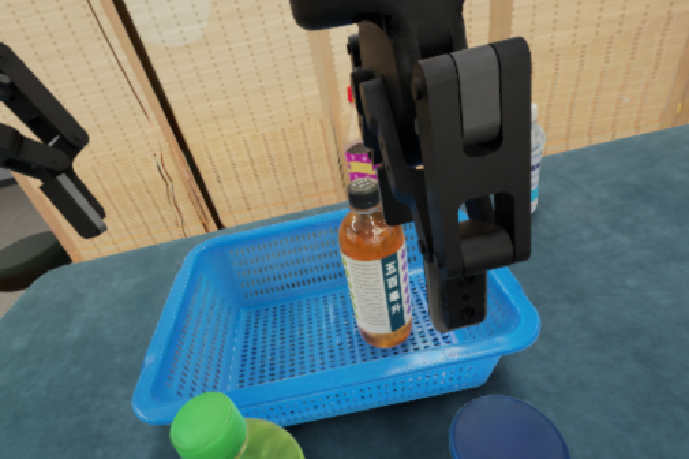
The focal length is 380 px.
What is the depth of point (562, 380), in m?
0.365
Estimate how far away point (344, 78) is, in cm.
114.2
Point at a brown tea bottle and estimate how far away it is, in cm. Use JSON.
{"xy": [366, 234], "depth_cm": 33.9}
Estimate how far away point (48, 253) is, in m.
1.434
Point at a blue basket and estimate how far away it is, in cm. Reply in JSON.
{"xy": [218, 268], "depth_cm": 50.7}
